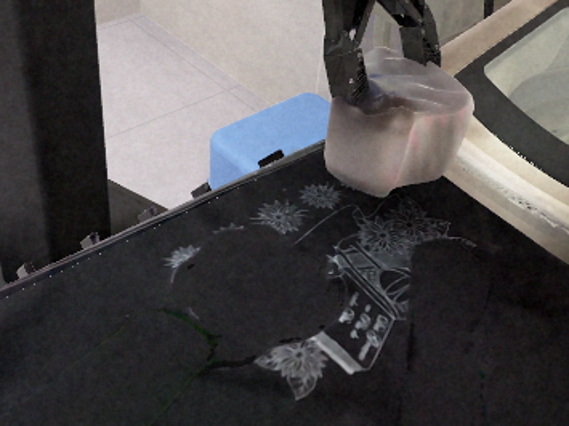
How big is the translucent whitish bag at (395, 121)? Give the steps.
Physical size ≈ 13.3 cm
Edges: (367, 193), (419, 64)
Size in pixels = √((419 − 367)² + (193 − 64)²) = 139 px
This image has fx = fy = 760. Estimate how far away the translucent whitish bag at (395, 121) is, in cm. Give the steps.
Distance from the camera = focal length × physical size / size in pixels = 760 × 13.3 / 139 = 72.7 cm
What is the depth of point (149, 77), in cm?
251.6
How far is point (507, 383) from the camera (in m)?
0.607
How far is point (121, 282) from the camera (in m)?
0.655
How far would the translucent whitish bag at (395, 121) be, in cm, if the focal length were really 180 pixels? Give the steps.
Distance from the camera = focal length × physical size / size in pixels = 180 × 13.3 / 139 = 17.2 cm
